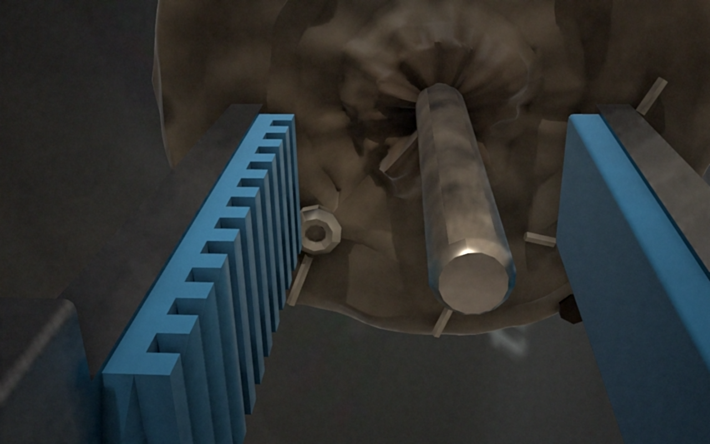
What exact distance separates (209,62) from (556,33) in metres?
0.047

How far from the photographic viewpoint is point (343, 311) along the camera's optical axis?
0.405ft

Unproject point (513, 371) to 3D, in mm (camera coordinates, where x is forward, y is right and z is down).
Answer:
(174, 36, 34)

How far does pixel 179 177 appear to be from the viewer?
6.7cm

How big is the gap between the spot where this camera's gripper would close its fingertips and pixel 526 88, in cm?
2.5

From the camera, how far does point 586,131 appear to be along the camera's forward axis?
0.251 ft

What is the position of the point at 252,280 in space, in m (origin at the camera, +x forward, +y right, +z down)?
(0.063, -0.008, 0.005)

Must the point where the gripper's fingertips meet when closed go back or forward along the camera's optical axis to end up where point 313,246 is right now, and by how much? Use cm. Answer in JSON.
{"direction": "forward", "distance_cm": 2.6}

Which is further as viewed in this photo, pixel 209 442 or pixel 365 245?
pixel 365 245

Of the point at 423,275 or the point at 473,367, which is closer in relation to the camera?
the point at 423,275

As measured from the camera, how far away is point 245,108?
3.32 inches

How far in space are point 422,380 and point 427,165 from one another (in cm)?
9.3

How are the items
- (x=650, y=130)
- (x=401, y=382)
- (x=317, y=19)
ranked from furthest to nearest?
(x=401, y=382)
(x=317, y=19)
(x=650, y=130)

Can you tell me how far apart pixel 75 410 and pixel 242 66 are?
74 millimetres

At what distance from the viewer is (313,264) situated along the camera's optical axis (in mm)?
118

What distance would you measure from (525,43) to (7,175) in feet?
0.289

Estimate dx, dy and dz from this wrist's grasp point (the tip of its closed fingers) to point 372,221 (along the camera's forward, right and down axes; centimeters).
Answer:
(2.6, -0.5, 0.5)

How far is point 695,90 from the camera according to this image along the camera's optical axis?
0.104m

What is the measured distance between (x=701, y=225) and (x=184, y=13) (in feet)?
0.243

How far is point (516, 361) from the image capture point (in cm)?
17.5

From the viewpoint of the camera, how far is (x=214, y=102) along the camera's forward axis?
109 mm

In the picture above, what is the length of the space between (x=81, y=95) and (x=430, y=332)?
0.255 ft

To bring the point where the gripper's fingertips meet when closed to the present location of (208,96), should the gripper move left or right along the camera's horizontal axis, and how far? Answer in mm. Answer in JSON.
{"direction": "left", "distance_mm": 29}

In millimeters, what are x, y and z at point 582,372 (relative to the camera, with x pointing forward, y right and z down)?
(184, 54, 36)

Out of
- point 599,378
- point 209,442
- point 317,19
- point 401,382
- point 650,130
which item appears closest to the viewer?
point 209,442

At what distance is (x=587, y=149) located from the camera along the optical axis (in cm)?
7.3

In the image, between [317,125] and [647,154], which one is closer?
[647,154]
